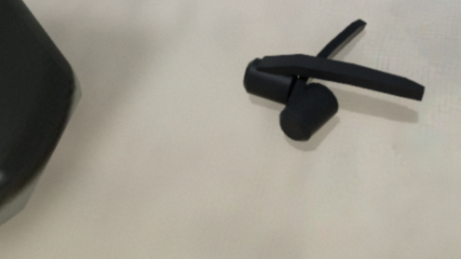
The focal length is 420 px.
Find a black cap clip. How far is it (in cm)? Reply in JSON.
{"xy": [317, 110], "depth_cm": 11.2}
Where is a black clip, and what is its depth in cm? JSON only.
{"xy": [264, 75], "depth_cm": 11.9}
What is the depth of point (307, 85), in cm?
11.8
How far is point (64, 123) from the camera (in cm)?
13.0
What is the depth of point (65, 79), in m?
0.127
